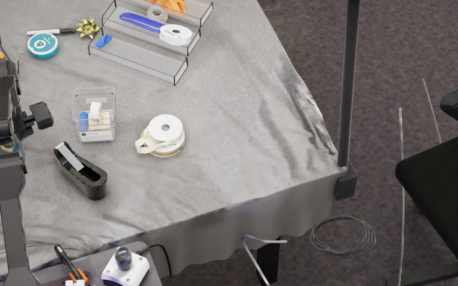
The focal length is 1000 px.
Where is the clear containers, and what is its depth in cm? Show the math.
Pixel: (162, 63)
Endpoints: (105, 12), (201, 47)
Span in the image = √((201 − 105)² + (47 − 12)²) = 102 px
Real span ≈ 27.0 cm
Distance = focal length × real span / span in the image = 1000 × 27.0 / 102 = 264.7 cm
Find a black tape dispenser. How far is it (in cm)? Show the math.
Pixel: (90, 181)
Endpoints: (57, 145), (106, 194)
Span in the image = √((106 − 57)² + (194 − 145)²) = 69 px
Real span ≈ 16.4 cm
Distance = focal length × real span / span in the image = 1000 × 16.4 / 69 = 237.7 cm
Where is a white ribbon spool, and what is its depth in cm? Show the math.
Pixel: (156, 128)
Endpoints: (139, 138), (182, 124)
Span in the image = √((182 − 139)² + (138 − 124)²) = 45 px
Real span ≈ 10.8 cm
Distance = focal length × real span / span in the image = 1000 × 10.8 / 45 = 240.0 cm
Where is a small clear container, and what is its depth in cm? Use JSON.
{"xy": [99, 130], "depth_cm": 238.7}
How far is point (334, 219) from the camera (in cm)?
243.3
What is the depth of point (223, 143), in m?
2.435
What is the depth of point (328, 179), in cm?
239.3
